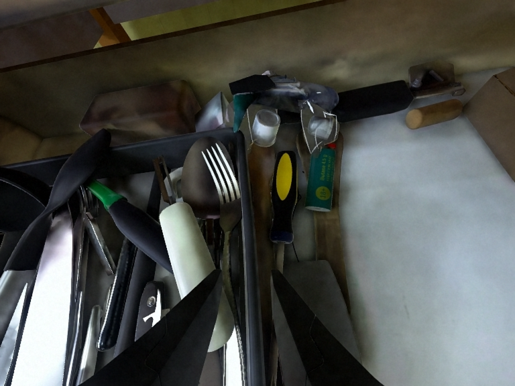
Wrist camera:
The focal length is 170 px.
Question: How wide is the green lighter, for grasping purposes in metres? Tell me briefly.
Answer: 0.025 meters

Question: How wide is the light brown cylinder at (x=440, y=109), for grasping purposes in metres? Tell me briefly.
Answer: 0.022 meters

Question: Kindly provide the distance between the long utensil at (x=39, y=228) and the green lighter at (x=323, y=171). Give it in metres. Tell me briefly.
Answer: About 0.283 meters apart.

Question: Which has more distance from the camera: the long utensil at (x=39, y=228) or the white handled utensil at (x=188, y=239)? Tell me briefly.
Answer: The long utensil sits farther back.

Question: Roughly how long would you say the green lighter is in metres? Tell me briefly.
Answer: close to 0.072 meters

